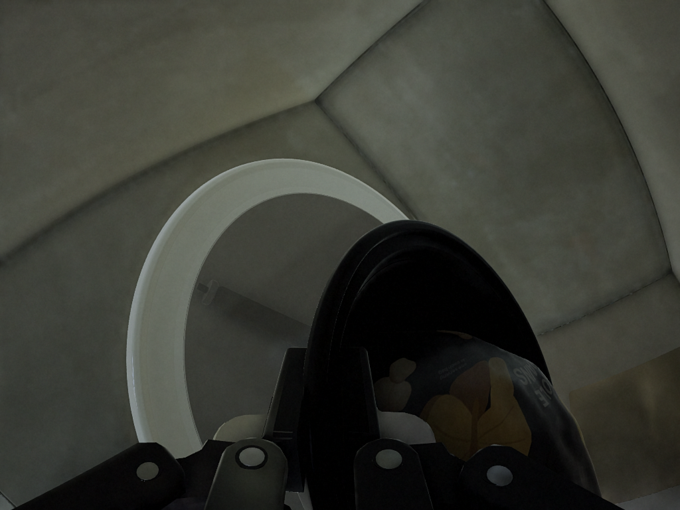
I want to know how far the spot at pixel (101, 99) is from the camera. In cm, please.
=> The depth of the spot at pixel (101, 99) is 7.8cm.
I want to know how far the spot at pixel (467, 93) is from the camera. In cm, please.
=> The depth of the spot at pixel (467, 93) is 25.1cm.
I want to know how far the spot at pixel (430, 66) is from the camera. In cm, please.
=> The depth of the spot at pixel (430, 66) is 24.9cm.
